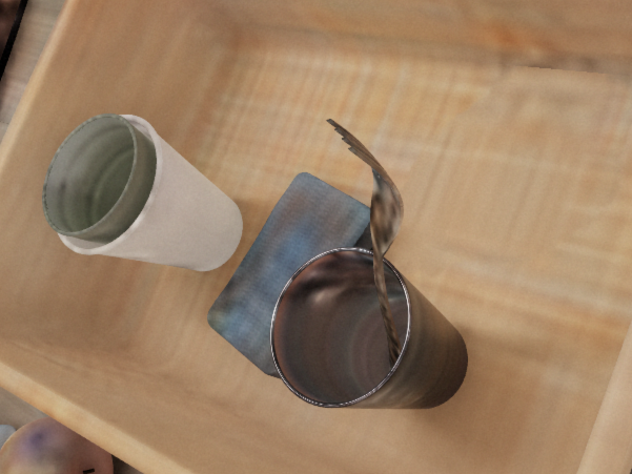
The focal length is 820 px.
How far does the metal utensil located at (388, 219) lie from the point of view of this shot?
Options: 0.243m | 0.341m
0.341m

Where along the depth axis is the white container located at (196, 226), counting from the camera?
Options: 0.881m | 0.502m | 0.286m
0.502m

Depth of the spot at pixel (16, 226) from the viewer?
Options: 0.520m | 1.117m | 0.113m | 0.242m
0.520m

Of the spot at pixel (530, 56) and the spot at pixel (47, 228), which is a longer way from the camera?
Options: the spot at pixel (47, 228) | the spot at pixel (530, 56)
the spot at pixel (47, 228)

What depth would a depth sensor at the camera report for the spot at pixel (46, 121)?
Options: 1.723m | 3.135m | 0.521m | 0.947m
0.521m

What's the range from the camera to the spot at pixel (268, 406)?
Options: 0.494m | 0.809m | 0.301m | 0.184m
0.494m

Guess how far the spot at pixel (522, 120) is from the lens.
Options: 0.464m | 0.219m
0.464m

